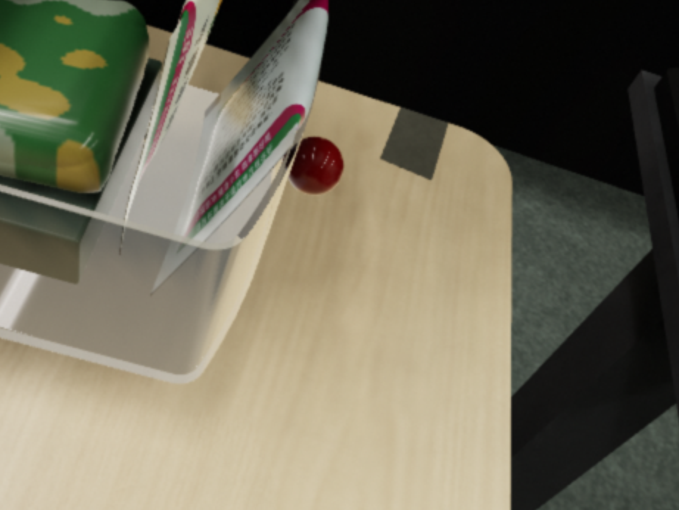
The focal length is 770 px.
pixel (268, 44) depth estimate: 23.7 cm.
farther item, pixel (626, 123) vs pixel (650, 246): Pixel (650, 246).
true distance pixel (178, 406) to pixel (585, 95): 108.4 cm.
viewer distance to pixel (632, 482): 106.8 cm.
camera-nearest of pixel (178, 406) and pixel (522, 372): Pixel (178, 406).
lens-to-pixel (585, 95) distance: 118.1 cm.
pixel (626, 123) to pixel (522, 372) straight line: 41.5 cm.
3D dist pixel (268, 44) to pixel (632, 482): 100.8 cm.
